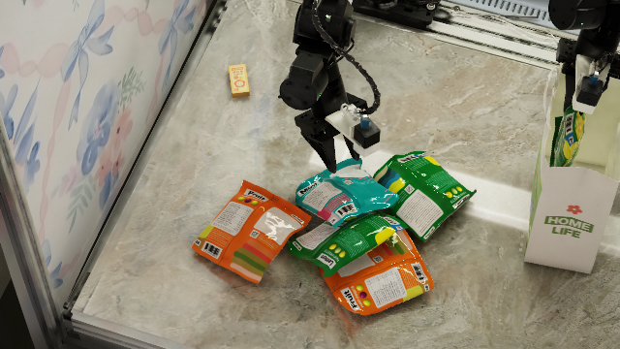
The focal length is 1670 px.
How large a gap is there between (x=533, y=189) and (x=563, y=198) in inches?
4.05

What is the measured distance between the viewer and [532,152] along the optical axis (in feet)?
9.121

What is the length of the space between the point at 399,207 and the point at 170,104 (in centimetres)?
46.9

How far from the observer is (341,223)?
266.1 centimetres

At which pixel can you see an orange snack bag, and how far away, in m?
(241, 228), 2.662 m

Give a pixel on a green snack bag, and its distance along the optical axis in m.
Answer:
[434, 188], 2.697 m

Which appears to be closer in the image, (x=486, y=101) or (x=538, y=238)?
(x=538, y=238)

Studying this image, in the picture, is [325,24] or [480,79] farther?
[480,79]

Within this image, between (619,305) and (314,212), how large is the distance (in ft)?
1.649

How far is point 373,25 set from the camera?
2936 mm

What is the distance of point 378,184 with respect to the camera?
2.695 meters

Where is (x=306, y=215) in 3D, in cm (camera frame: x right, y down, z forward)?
(-0.5, 6.6, 268.4)

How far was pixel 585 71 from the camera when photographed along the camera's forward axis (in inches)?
95.58

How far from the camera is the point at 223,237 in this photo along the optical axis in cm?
265.7

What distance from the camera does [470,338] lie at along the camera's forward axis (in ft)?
8.490

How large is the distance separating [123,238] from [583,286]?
74.1 centimetres

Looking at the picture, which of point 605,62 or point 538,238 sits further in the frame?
point 538,238

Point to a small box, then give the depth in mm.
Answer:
[237, 78], 2858 mm

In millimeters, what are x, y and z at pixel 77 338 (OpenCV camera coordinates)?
(-379, 267, 2713)

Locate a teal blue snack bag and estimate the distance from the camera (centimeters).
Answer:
(334, 206), 264.2 centimeters

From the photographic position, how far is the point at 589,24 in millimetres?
2381
